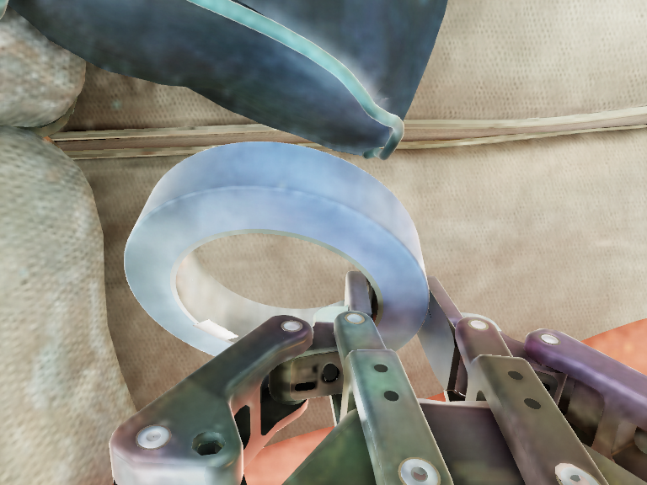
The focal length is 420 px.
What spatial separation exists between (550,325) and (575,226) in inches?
2.84

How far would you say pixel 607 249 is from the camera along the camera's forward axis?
0.301 meters

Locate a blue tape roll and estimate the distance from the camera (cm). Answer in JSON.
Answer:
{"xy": [317, 187], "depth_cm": 11.9}

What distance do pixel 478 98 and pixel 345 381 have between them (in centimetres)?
22.1

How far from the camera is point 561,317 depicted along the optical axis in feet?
0.989

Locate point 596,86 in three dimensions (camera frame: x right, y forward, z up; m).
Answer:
(0.169, 0.263, 0.097)

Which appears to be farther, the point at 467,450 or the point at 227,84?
the point at 227,84

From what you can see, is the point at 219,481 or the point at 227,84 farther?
the point at 227,84

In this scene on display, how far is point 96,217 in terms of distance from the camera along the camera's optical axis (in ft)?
0.669

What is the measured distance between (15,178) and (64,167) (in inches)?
0.97

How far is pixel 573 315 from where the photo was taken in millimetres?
302

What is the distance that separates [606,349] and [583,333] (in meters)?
0.122

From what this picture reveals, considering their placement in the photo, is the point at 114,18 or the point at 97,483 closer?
the point at 114,18

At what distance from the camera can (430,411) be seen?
0.302 feet

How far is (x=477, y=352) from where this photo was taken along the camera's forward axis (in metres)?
0.110

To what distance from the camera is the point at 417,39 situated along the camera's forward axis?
0.156m

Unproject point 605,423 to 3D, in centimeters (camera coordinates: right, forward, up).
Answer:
(7.0, 10.5, -4.5)

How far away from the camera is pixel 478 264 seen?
0.291 metres
